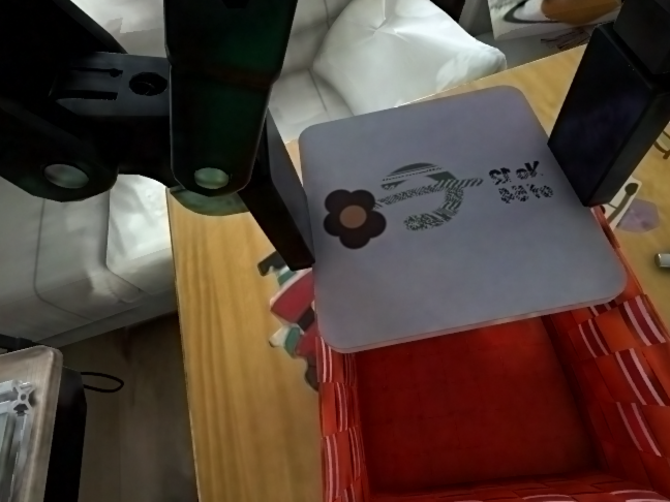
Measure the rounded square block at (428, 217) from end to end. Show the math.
Physical size ≈ 6.7 cm
Edges: (313, 240), (573, 190)
Size in pixels = √((573 - 313)² + (240 - 190)²) = 265 px
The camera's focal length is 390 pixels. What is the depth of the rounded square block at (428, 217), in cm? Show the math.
Distance = focal length · physical size / size in pixels = 390 · 6.7 / 265 = 9.9 cm
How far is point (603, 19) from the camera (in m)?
1.06
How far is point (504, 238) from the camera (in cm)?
9.3
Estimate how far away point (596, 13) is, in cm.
103.4
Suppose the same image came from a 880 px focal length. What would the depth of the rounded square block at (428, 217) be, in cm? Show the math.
Distance = focal length · physical size / size in pixels = 880 · 6.7 / 265 = 22.2 cm
